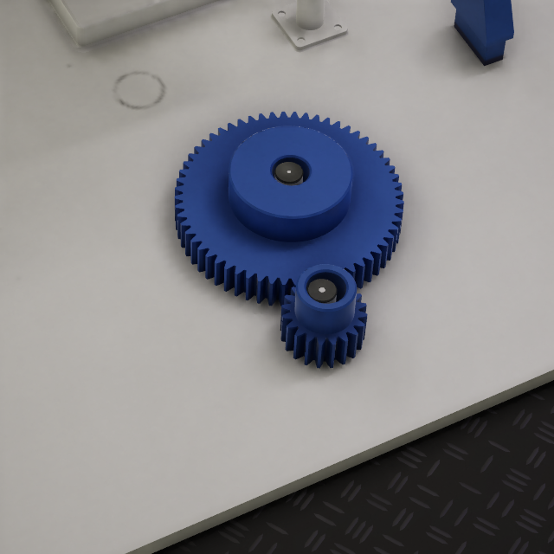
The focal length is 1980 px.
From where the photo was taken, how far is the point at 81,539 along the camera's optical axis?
18.91 inches

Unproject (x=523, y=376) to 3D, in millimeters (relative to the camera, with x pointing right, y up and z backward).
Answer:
(64, -26, -515)

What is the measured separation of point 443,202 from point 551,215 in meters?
0.030

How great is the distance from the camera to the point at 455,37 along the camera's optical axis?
1.943 ft

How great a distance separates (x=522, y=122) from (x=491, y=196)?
0.031 meters

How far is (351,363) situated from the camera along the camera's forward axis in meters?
0.516

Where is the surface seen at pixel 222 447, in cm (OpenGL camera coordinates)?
(-1.4, -4.3, -49.8)

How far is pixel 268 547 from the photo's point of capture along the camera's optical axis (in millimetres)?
487

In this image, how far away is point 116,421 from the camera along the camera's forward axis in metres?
0.502

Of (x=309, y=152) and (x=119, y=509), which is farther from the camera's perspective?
(x=309, y=152)

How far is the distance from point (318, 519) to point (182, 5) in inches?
6.94

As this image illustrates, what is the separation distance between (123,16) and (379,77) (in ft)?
0.254

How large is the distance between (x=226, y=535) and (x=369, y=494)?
38mm

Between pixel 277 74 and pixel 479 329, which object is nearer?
pixel 479 329

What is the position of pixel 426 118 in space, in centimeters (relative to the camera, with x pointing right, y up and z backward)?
(4.3, 4.6, -57.1)

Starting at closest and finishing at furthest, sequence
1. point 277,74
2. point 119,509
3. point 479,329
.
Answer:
1. point 119,509
2. point 479,329
3. point 277,74

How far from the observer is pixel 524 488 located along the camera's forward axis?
500 millimetres

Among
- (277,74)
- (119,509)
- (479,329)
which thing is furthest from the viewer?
(277,74)

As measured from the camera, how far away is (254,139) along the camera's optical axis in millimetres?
537

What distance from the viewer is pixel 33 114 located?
56.7cm

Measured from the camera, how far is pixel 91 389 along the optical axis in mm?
508
